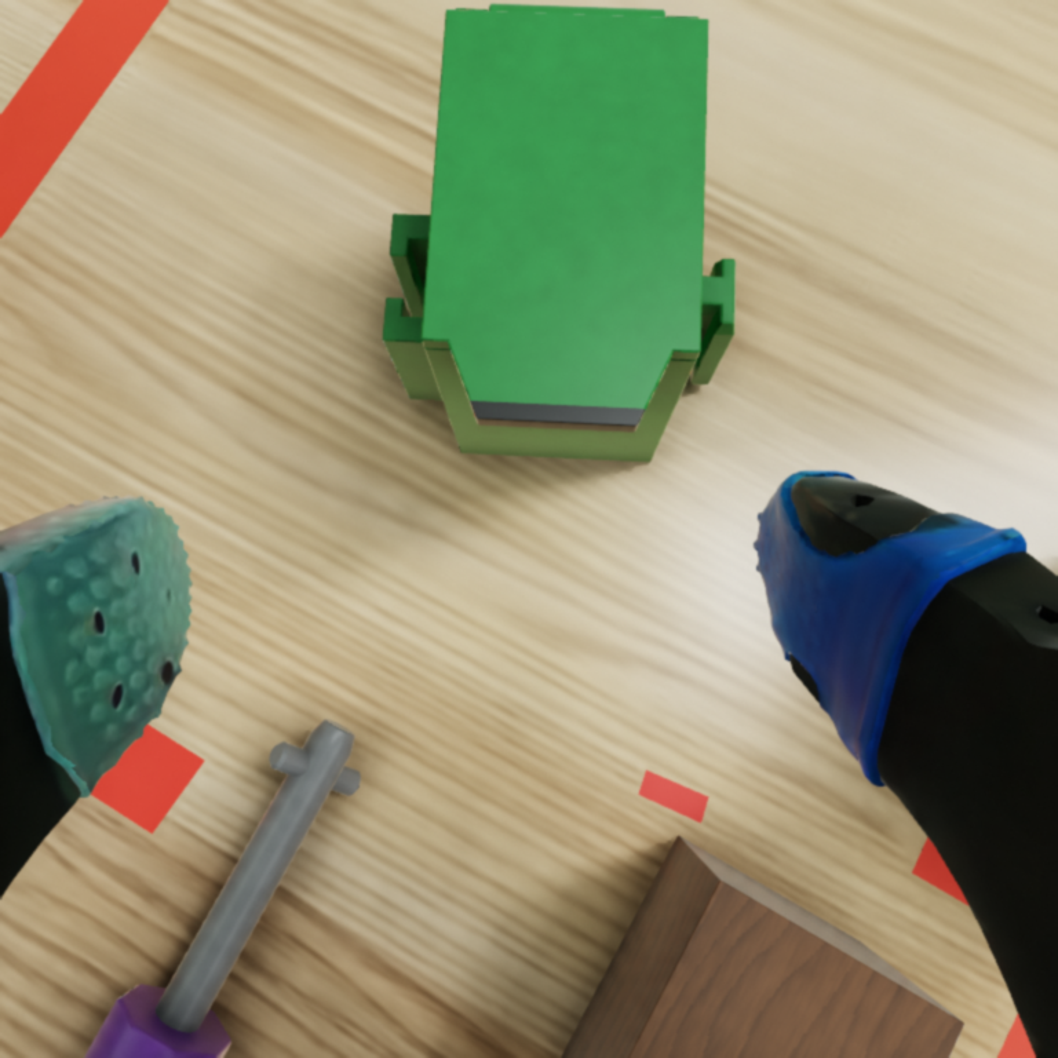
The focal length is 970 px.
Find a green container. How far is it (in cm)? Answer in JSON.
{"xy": [517, 229], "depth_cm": 16.2}
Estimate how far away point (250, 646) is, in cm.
22.8
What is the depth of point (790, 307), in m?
0.240
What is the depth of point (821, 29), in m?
0.253
